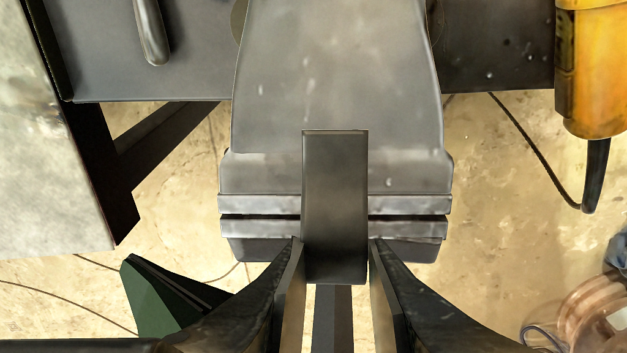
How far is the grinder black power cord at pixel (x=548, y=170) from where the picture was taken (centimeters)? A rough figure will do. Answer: 50cm
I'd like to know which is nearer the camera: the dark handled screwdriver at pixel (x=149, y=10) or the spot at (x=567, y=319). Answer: the dark handled screwdriver at pixel (x=149, y=10)
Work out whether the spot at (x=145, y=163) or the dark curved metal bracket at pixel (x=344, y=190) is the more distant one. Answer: the spot at (x=145, y=163)
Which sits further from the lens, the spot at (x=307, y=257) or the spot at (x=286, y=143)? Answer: the spot at (x=286, y=143)
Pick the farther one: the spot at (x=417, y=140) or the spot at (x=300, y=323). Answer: the spot at (x=417, y=140)
